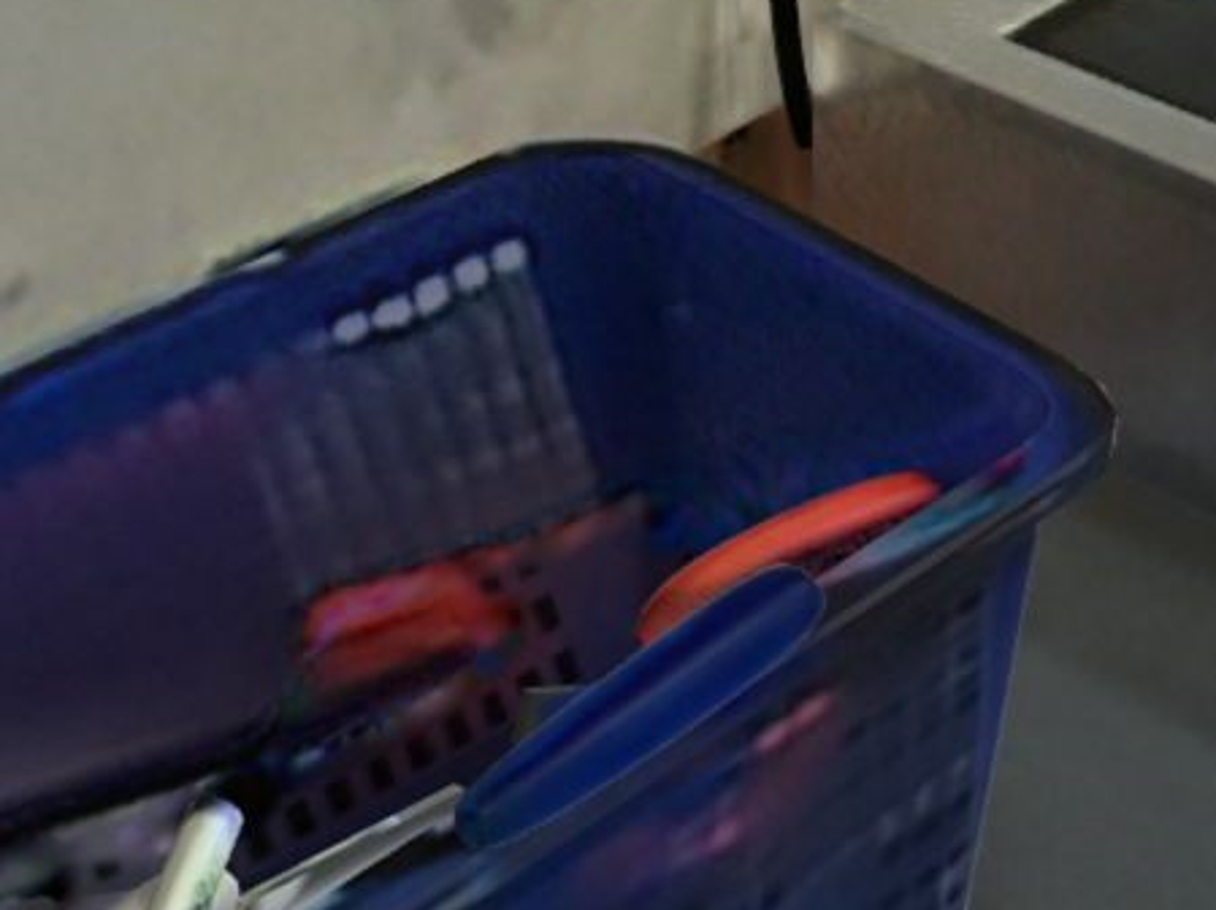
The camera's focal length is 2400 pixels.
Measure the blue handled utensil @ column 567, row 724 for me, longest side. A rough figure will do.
I make the blue handled utensil @ column 567, row 724 about 3 in.
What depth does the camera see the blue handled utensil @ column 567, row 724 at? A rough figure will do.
I'd say 16 in.
